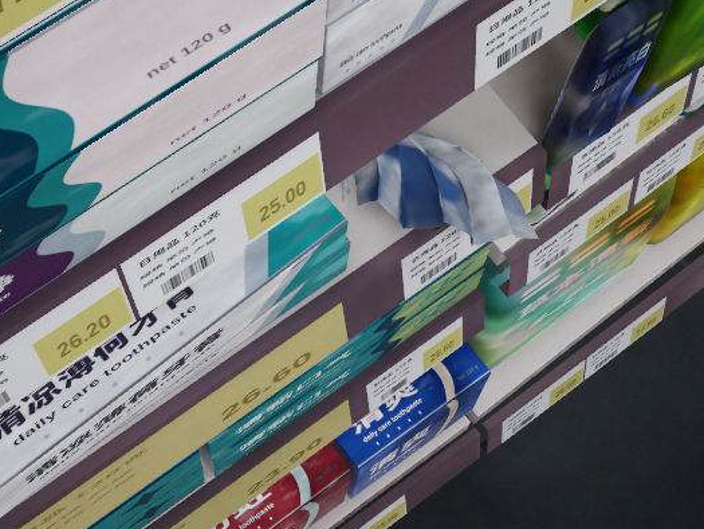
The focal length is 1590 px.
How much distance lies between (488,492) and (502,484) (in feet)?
0.048

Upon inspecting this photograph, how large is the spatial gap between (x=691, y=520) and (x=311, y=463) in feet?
1.554

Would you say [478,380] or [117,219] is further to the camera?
[478,380]

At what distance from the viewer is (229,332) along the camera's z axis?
73.0cm

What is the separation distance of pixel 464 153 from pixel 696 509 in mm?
764

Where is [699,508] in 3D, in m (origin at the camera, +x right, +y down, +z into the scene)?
(0.319, 0.224, 1.457)

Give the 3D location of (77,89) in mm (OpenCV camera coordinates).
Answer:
(-81, -51, 467)

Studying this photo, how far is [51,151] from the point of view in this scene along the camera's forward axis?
1.511 ft

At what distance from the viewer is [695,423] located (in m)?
1.483

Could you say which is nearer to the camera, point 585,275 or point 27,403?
point 27,403

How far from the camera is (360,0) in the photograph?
1.697 ft

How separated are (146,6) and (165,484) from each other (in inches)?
19.53

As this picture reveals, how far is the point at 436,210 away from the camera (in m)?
0.789

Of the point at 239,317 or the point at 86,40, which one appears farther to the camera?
the point at 239,317

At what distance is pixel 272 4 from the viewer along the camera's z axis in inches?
18.91

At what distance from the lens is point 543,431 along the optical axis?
147.2 centimetres

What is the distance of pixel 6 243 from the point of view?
18.93 inches
